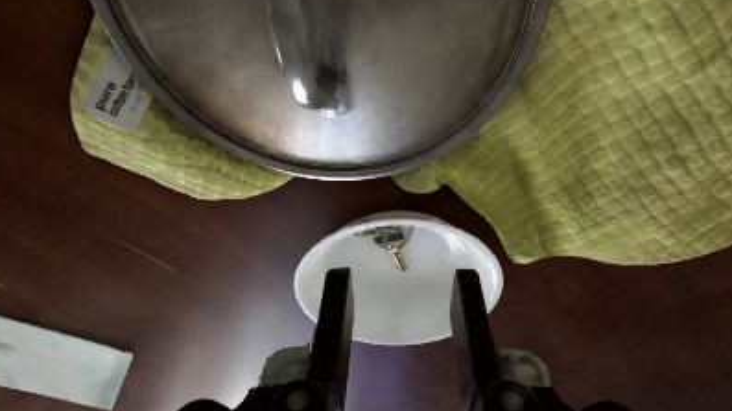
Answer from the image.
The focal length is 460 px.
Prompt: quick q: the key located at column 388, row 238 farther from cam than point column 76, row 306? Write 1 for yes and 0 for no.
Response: 0

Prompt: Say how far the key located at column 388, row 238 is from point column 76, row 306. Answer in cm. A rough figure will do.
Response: about 27 cm

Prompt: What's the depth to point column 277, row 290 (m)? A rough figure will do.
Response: about 0.37 m

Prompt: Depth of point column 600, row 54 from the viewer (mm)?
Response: about 211 mm

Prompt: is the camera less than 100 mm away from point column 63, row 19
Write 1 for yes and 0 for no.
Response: 0

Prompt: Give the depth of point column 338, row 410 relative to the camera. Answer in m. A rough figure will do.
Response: about 0.12 m

